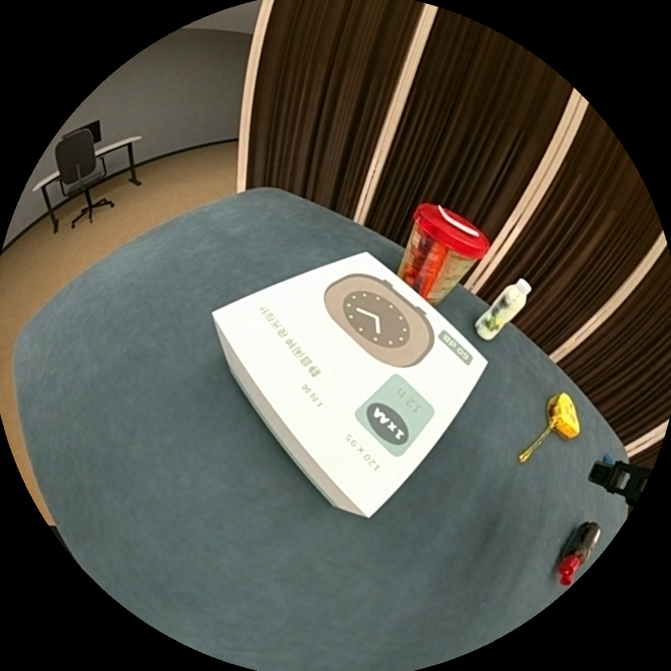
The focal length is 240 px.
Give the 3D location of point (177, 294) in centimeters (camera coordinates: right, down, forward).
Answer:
(-20.9, -5.4, 26.4)

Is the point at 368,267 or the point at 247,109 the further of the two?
the point at 247,109

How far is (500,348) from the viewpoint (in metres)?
0.334

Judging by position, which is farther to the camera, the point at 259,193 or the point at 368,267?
the point at 259,193

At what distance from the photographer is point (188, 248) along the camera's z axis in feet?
1.057

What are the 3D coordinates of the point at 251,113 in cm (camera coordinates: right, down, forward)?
(-27.4, -72.2, 49.6)

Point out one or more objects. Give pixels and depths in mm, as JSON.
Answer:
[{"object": "white bottle", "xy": [510, 306], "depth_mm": 276}, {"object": "product box", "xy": [334, 379], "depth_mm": 143}, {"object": "yellow case", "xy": [557, 409], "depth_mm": 254}]

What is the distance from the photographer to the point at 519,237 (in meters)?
0.543

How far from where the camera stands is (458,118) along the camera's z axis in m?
0.438

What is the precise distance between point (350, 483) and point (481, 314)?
1.287ft

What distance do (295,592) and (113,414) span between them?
241 millimetres

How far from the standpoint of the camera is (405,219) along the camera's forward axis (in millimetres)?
791

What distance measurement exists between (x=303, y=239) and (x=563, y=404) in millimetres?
539

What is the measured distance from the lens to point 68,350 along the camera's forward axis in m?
0.170

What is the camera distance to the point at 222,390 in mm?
210

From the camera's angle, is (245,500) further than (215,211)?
No

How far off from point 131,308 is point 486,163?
2.972 ft

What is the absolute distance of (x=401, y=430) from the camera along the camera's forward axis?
0.131 meters
